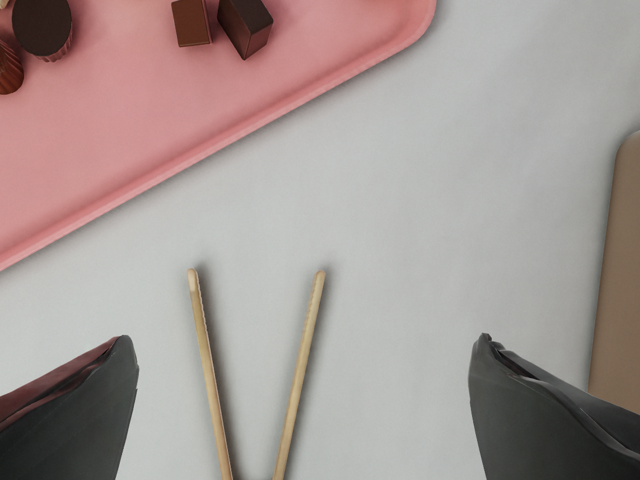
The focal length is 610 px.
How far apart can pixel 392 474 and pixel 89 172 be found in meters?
0.207

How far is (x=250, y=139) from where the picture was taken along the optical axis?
31.3 centimetres

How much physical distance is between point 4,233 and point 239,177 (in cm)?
11.4

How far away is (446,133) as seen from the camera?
0.327 m

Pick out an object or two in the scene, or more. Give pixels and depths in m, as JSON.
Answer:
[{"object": "dark rectangular chocolate", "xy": [254, 24], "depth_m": 0.289}, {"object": "dark oval chocolate", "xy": [49, 38], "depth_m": 0.287}, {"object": "brown rectangular chocolate", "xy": [190, 10], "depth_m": 0.291}]

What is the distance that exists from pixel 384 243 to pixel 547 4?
0.550 feet

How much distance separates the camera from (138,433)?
0.287 m

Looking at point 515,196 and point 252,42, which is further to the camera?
point 515,196

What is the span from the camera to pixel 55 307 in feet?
0.950

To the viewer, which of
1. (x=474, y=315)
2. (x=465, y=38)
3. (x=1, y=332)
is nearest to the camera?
(x=1, y=332)

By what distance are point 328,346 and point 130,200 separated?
4.77 inches

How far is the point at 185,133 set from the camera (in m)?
0.305

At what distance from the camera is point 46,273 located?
0.955 feet

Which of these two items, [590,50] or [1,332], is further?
[590,50]

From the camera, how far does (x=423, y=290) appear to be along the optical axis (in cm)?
31.3

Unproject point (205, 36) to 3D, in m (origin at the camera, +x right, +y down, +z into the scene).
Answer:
(-0.054, -0.096, 0.289)

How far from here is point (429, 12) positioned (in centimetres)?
31.6

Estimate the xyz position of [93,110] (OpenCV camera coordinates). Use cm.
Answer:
(-11.2, -6.4, 30.0)
